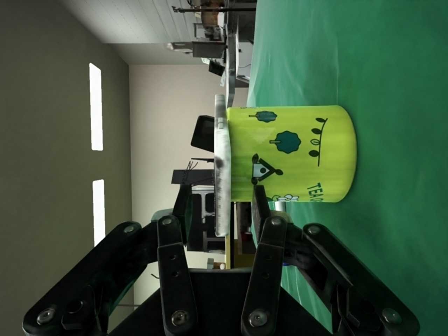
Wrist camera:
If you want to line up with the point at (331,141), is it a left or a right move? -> Right.
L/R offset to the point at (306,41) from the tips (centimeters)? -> Right 9.7 centimetres.
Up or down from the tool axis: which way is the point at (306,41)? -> Up.
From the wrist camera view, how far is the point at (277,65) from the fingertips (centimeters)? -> 35.3 centimetres.
